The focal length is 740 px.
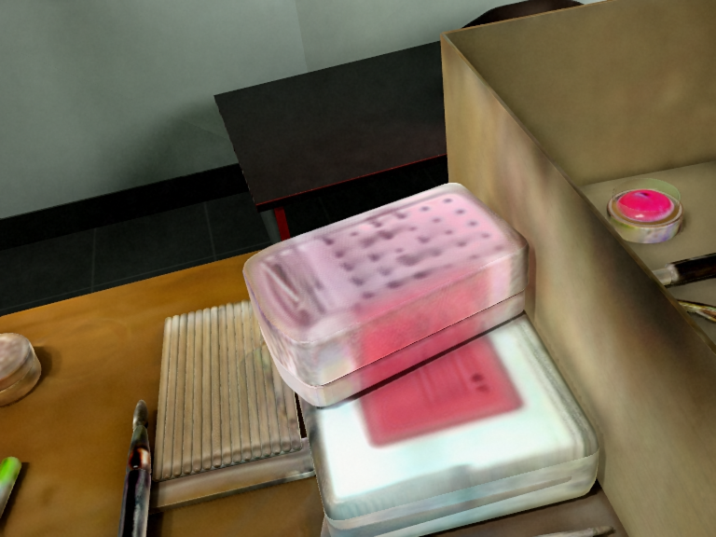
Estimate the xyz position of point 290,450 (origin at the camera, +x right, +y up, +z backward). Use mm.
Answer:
(-28, -76, -312)

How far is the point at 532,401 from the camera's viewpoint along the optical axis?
0.910 feet

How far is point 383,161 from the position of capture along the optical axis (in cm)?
146.2

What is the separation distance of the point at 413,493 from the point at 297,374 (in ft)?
0.198

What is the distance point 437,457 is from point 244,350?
0.436 feet

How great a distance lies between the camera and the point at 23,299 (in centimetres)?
179.5

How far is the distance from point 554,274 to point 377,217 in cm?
8.0

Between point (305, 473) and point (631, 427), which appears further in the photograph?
point (305, 473)

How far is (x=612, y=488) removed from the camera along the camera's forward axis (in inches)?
10.70

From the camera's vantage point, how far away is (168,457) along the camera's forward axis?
0.314 meters

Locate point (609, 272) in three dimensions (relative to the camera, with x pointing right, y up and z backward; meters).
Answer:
(0.078, -0.001, -0.232)

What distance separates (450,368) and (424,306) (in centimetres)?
3.2

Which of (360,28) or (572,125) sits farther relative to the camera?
(360,28)

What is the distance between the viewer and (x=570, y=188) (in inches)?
9.79

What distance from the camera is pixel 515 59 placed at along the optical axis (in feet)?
1.267

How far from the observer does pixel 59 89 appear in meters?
1.798

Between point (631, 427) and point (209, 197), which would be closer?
point (631, 427)
